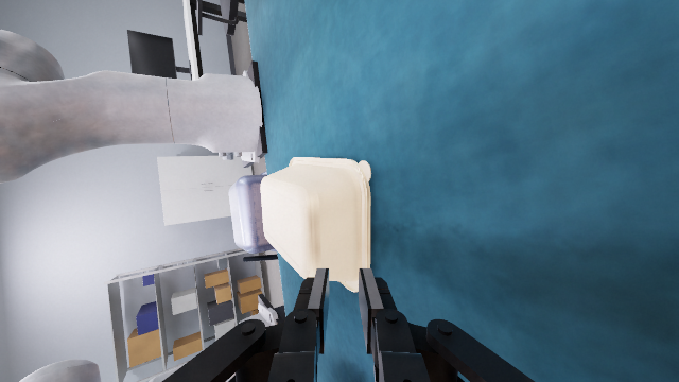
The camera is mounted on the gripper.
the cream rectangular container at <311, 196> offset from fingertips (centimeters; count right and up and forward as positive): [-2.5, 3.8, 7.1]
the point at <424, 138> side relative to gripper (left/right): right
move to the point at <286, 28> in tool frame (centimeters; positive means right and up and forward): [-7.2, 23.1, 22.8]
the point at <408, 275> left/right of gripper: right
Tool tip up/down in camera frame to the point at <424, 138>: up
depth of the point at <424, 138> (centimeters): 14.9
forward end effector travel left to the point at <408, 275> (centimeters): 4.0
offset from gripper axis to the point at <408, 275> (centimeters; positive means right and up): [4.8, -1.4]
